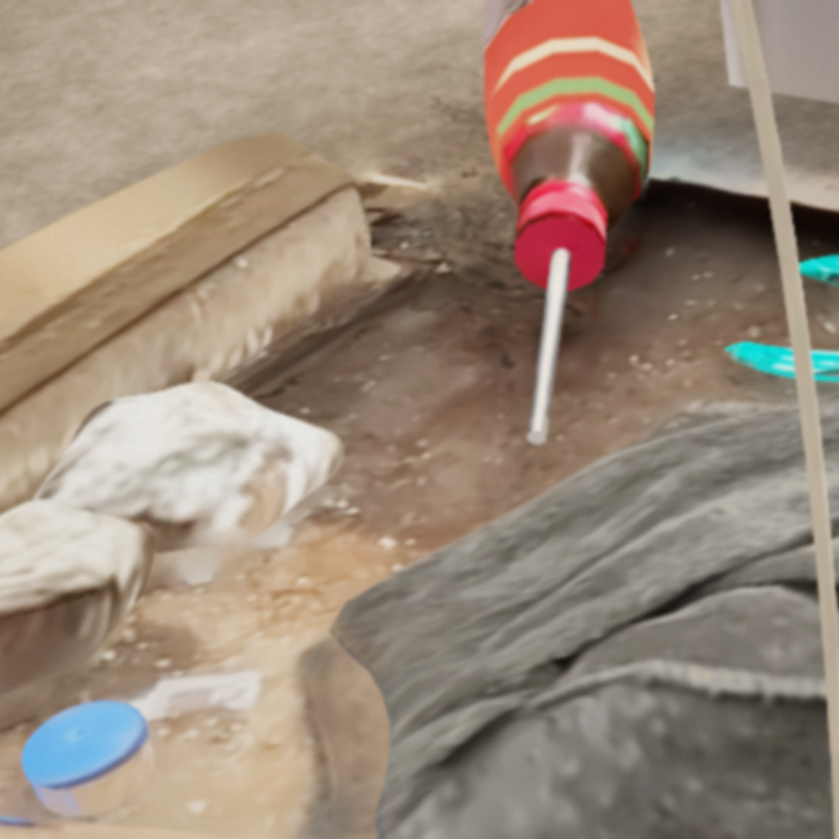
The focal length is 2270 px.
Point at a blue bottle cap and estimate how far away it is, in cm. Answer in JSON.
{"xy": [98, 737], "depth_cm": 56.2}
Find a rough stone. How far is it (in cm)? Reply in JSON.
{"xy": [197, 445], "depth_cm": 62.6}
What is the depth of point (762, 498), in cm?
56.2
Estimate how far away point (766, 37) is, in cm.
79.0
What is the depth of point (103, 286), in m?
0.708
